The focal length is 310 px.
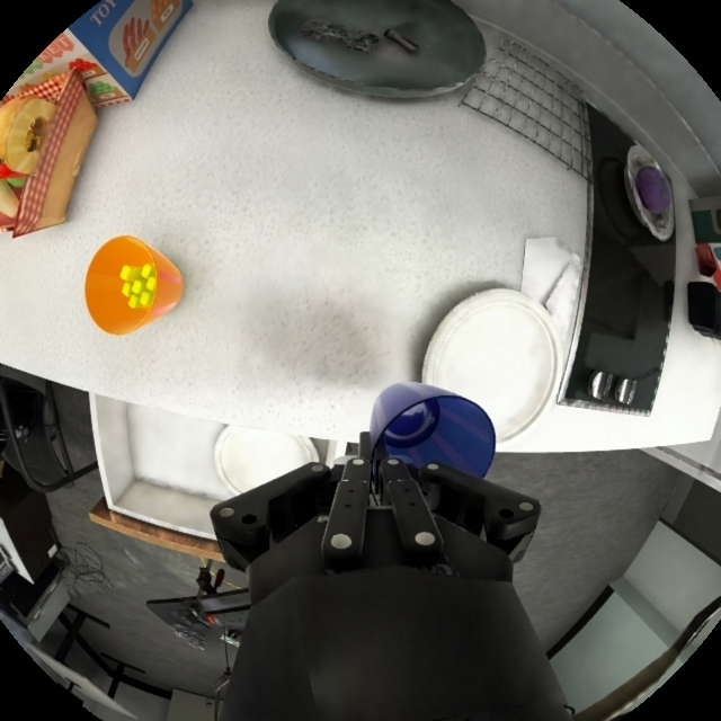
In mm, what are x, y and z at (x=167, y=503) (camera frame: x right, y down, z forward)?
(-340, 251, 423)

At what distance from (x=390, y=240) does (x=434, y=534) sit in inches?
10.33

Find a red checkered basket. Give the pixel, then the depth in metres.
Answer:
[56,202], 0.186 metres

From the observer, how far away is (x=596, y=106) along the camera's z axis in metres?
0.267

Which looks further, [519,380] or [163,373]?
[519,380]

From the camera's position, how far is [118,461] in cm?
39.3

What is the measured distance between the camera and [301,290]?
280 millimetres

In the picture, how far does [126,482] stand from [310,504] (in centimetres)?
52.0

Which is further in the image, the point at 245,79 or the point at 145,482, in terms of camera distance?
the point at 145,482

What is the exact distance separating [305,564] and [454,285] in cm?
28.5

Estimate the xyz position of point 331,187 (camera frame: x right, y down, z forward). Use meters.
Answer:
(-0.028, -0.168, 0.263)

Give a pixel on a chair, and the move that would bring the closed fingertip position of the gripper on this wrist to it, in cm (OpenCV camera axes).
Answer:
[38,466], offset (-120.5, 34.3, 44.6)

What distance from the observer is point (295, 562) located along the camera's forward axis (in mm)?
77

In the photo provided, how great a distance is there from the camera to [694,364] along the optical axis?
41.3 centimetres

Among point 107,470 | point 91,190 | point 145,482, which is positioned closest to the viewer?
point 91,190

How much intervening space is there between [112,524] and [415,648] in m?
0.567

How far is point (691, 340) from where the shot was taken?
39.5 cm

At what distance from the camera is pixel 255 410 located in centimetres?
29.6

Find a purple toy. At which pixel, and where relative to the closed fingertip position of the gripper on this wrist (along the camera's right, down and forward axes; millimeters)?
(653, 194), offset (435, -303, 73)

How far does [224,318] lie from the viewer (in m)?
0.274
